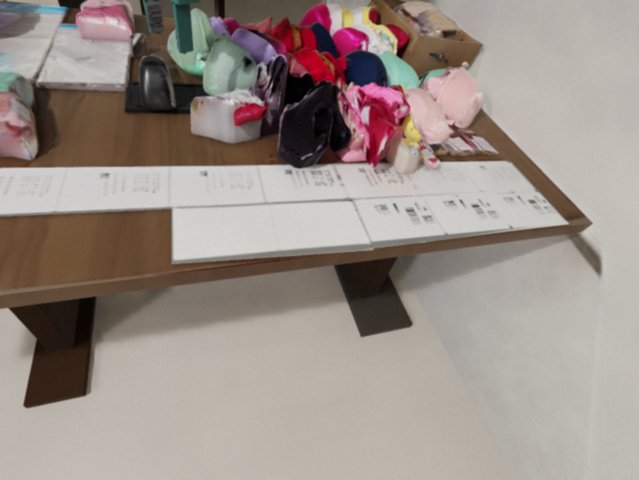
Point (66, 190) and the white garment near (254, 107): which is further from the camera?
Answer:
white garment near (254, 107)
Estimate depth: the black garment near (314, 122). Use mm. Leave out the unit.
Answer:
632
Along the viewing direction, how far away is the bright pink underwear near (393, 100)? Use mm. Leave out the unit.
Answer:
668
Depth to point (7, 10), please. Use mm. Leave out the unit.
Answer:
855
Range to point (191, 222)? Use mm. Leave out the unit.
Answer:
534
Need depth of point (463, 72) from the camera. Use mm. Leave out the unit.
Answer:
889
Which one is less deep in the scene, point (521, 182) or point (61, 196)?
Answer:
point (61, 196)
